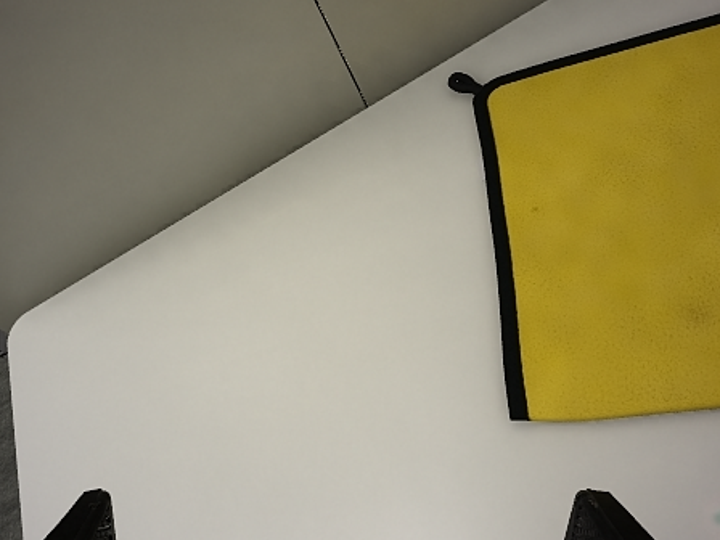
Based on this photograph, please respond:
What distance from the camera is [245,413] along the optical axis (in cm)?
51.6

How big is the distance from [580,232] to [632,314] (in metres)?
0.07

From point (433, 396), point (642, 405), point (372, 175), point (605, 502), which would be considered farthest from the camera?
point (372, 175)

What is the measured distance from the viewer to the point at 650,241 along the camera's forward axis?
1.523ft

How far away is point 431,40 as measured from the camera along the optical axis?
0.60m

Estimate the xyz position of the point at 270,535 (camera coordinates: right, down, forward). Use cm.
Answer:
(-5.8, 17.4, 46.5)

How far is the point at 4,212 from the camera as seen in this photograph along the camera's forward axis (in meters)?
0.57

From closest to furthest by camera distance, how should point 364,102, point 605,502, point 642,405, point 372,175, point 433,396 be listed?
point 605,502, point 642,405, point 433,396, point 372,175, point 364,102

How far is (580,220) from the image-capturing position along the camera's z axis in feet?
1.60

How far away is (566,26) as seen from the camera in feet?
1.91

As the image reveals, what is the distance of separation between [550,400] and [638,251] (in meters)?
0.11

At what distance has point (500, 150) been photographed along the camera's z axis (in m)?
0.54

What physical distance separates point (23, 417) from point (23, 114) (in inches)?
9.94

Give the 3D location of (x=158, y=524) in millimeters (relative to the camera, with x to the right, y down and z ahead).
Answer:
(-142, 180, 497)

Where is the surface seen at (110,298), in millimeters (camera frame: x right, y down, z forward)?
(-220, 25, 620)

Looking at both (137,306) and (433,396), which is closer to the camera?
(433,396)

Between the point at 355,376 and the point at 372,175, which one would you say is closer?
the point at 355,376

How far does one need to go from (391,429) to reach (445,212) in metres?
0.17

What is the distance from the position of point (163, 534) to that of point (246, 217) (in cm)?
26.0

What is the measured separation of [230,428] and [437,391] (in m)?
0.15

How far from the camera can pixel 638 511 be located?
400 mm

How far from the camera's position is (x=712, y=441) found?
40.4 centimetres

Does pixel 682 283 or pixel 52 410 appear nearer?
pixel 682 283
